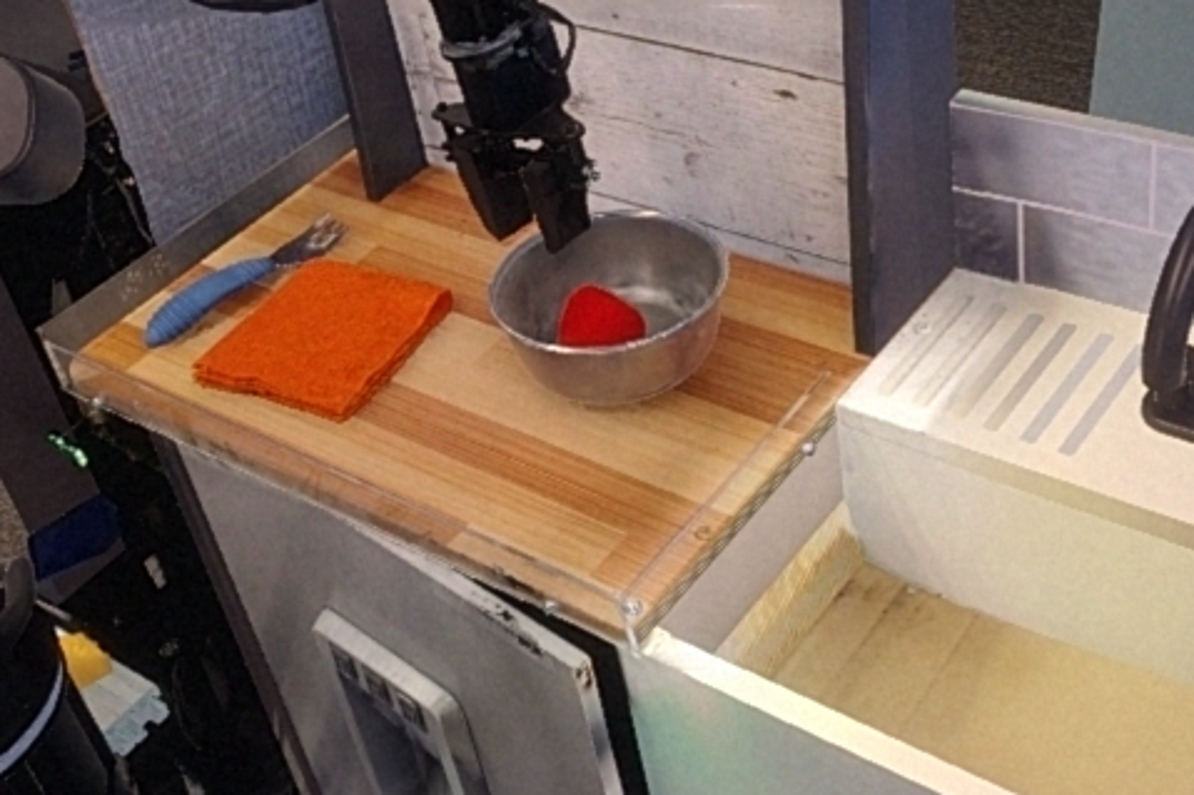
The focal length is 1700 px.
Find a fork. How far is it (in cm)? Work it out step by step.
Pixel: (193, 300)
Opposite edges: (144, 333), (333, 226)
Apparent size = sqrt((333 - 144)**2 + (333 - 226)**2) = 217 px
Actual size ~ 12.6 cm
Depth = focal length * actual size / apparent size = 1700 * 12.6 / 217 = 98.7 cm
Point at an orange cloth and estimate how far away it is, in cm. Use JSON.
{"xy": [307, 335], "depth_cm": 88.6}
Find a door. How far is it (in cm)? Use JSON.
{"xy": [454, 679], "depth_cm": 80.5}
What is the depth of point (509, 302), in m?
0.84
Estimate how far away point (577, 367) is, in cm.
78.5
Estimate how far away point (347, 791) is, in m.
1.05
